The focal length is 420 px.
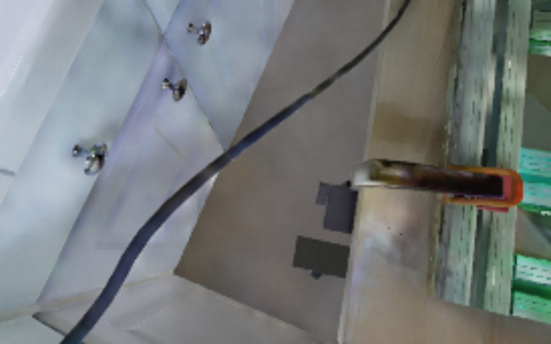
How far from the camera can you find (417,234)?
354mm

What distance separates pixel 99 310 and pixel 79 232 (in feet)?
1.12

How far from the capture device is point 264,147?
3.732 feet

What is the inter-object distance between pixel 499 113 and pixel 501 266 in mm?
103

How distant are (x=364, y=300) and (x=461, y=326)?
0.216ft

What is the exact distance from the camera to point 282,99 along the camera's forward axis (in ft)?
3.81

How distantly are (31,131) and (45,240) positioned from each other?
0.473ft

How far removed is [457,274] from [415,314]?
53mm

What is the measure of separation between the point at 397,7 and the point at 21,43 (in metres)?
0.31

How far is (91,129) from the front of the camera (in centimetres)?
35.1

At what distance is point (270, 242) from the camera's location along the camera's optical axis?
1.10m

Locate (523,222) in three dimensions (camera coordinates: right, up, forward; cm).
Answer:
(15.6, -3.0, 32.3)

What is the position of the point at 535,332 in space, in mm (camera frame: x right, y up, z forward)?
(170, -107, 345)

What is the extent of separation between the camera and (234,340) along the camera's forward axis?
0.62 meters

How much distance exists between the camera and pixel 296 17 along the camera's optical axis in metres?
1.20

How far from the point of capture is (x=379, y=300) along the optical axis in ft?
1.14

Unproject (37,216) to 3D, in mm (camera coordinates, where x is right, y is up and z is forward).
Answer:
(-201, -36, 321)

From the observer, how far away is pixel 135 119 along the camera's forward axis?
43.7cm
